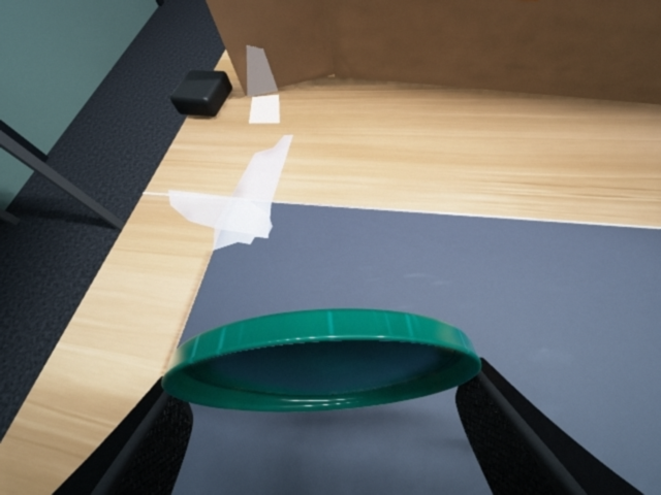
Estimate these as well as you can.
From the viewpoint of this photo, the spot at (401,78) is 29.8 cm away.
Of the green round disc located at (339,374) and the spot at (598,433), the camera is closer to the green round disc located at (339,374).
From the lens, the power brick located at (199,96) is about 29.9 cm away.
Comparing the spot at (429,250) with the spot at (214,388), the nearer to the camera is the spot at (214,388).
Measured from the camera, the farther of the spot at (43,360) and the spot at (294,203) is the spot at (43,360).
Relative to the camera, the spot at (546,304) sits at a depth of 18.6 cm.
